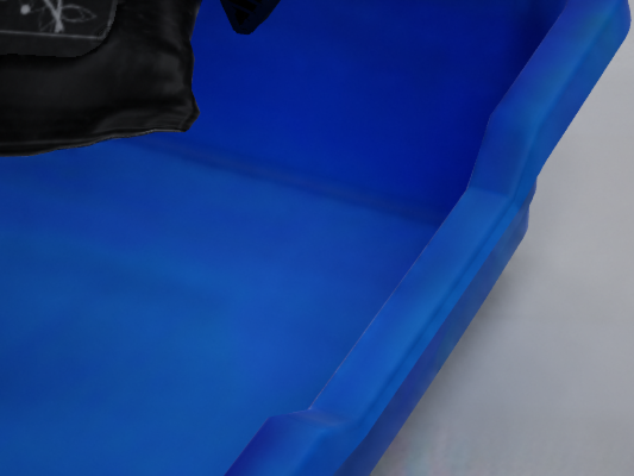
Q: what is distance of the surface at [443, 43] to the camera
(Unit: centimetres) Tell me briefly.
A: The surface at [443, 43] sits about 40.3cm away.
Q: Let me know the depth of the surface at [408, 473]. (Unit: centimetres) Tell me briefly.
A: Estimated at 36.7cm.
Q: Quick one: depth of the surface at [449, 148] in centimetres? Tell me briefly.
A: Estimated at 41.6cm.
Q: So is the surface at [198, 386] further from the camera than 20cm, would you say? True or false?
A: True
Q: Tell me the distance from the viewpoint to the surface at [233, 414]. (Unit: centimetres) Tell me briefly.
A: Somewhere near 38.2cm.
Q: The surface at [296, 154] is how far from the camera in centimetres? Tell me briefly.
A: Approximately 44.2cm.
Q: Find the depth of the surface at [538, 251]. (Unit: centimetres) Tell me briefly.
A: Somewhere near 41.9cm.
